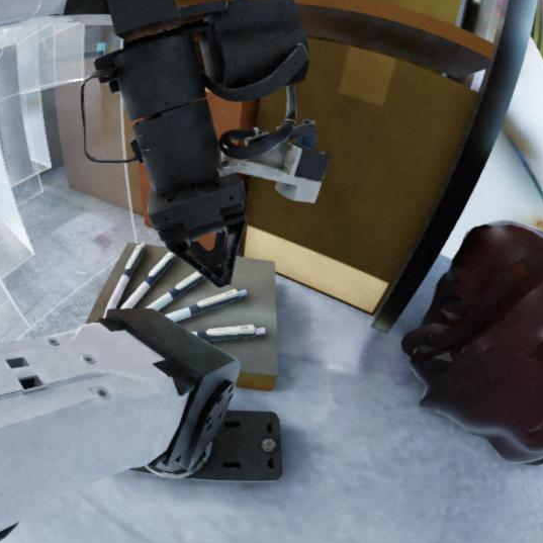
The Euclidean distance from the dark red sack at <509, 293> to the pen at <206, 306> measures 0.32 meters.
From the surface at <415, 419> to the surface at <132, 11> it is 0.45 meters.
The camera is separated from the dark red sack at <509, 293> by 0.21 meters.
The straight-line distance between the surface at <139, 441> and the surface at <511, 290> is 0.32 meters.
